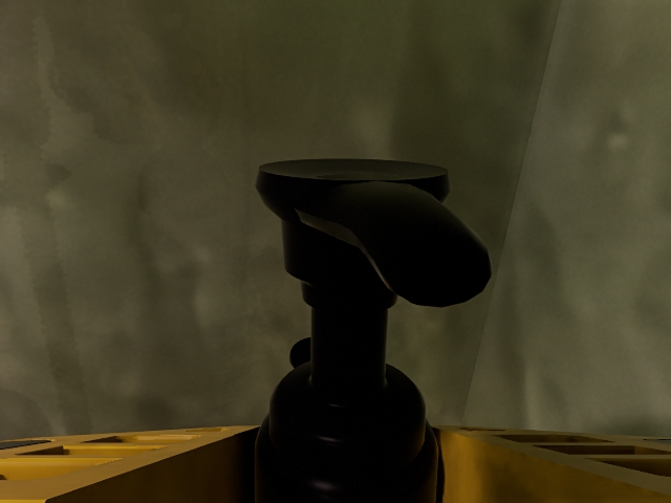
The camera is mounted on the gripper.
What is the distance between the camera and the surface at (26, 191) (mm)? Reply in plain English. 178 mm or so.
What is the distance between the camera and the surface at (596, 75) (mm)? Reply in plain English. 213 mm or so.
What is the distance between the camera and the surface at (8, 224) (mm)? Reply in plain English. 181 mm or so.
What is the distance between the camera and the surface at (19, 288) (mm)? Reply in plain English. 192 mm or so.
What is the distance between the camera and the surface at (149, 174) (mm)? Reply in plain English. 192 mm or so.
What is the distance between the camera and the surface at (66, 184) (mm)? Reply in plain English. 182 mm or so.
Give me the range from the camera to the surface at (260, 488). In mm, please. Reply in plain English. The depth is 67 mm.
